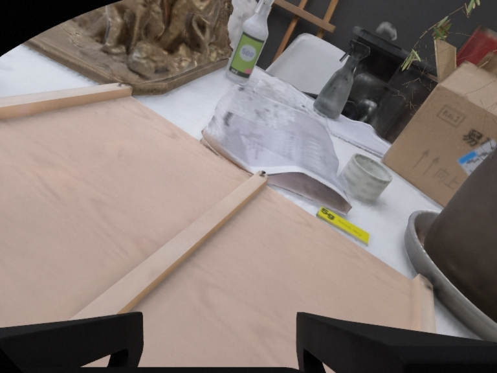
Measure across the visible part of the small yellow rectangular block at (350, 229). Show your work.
Actual size ≈ 8.8 cm
Opposite edges: (318, 210), (368, 240)
Size in pixels = √((368 - 318)² + (240 - 210)²) = 58 px
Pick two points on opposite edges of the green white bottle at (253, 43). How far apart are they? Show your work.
Actual size ≈ 6.7 cm
Opposite edges: (237, 38), (263, 47)
Size in pixels = √((263 - 237)² + (47 - 38)²) = 28 px
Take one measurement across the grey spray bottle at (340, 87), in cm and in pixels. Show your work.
Actual size ≈ 6.7 cm
Opposite edges: (328, 81), (349, 93)
Size in pixels = √((349 - 328)² + (93 - 81)²) = 24 px
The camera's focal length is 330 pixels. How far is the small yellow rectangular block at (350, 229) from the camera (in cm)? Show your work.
Distance from the camera = focal length · actual size / size in pixels = 330 · 8.8 / 58 = 50.1 cm
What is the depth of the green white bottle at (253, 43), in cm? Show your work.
Distance from the camera = focal length · actual size / size in pixels = 330 · 6.7 / 28 = 79.0 cm
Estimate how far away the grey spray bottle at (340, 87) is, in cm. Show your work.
Distance from the camera = focal length · actual size / size in pixels = 330 · 6.7 / 24 = 92.1 cm
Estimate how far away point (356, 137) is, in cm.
88.8
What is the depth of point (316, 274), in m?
0.393
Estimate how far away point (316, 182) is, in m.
0.587
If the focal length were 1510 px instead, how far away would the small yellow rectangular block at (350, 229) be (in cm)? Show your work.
Distance from the camera = focal length · actual size / size in pixels = 1510 · 8.8 / 58 = 229.1 cm
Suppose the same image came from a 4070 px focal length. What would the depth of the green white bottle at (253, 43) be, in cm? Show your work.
Distance from the camera = focal length · actual size / size in pixels = 4070 · 6.7 / 28 = 973.9 cm
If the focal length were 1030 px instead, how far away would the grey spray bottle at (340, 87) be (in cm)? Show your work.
Distance from the camera = focal length · actual size / size in pixels = 1030 · 6.7 / 24 = 287.5 cm
